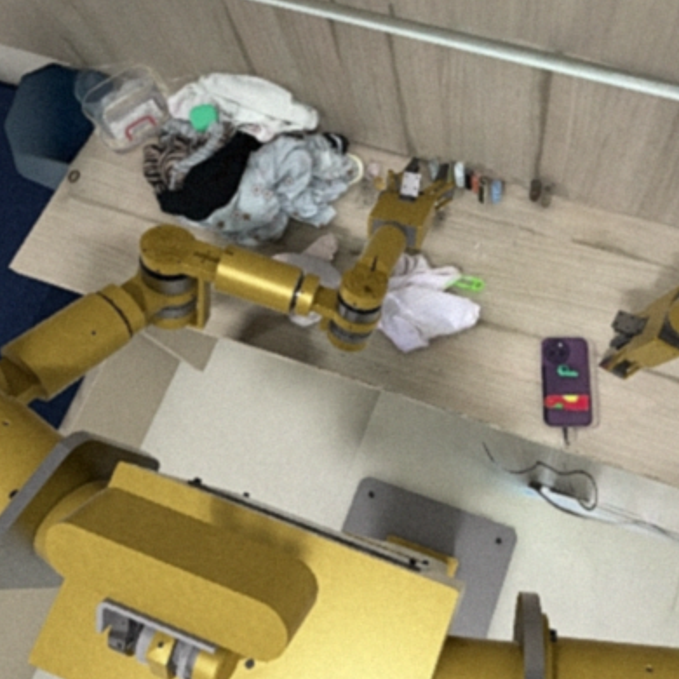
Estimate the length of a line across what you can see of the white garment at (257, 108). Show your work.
Actual span: about 26.3 cm
Opposite edges: (183, 88), (316, 125)
Apparent span = sqrt((316 - 183)^2 + (125 - 88)^2) = 138 px
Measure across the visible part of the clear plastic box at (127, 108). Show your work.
Actual span: about 14.4 cm
Opposite edges: (108, 78), (147, 140)
Apparent span = sqrt((147 - 108)^2 + (140 - 78)^2) = 73 px
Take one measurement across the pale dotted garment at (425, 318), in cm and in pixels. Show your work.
Actual span: about 15.1 cm
Opposite edges: (415, 348), (445, 266)
Apparent span = sqrt((445 - 415)^2 + (348 - 266)^2) = 87 px
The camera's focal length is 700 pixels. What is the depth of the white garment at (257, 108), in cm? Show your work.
Distance from the camera = focal length * actual span / apparent span = 700 * 26.3 / 138 = 133.4 cm
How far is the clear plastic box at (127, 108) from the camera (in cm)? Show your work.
Distance from the camera = focal length * actual span / apparent span = 700 * 14.4 / 73 = 138.1 cm
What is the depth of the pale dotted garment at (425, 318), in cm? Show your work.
Distance from the camera = focal length * actual span / apparent span = 700 * 15.1 / 87 = 121.5 cm
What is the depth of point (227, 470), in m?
1.961
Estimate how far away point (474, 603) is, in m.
1.765
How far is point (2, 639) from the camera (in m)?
1.682
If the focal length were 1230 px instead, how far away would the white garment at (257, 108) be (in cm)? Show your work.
Distance from the camera = focal length * actual span / apparent span = 1230 * 26.3 / 138 = 234.4 cm
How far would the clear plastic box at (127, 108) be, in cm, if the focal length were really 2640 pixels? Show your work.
Distance from the camera = focal length * actual span / apparent span = 2640 * 14.4 / 73 = 520.8 cm
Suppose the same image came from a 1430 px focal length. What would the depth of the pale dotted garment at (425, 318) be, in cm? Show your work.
Distance from the camera = focal length * actual span / apparent span = 1430 * 15.1 / 87 = 248.2 cm
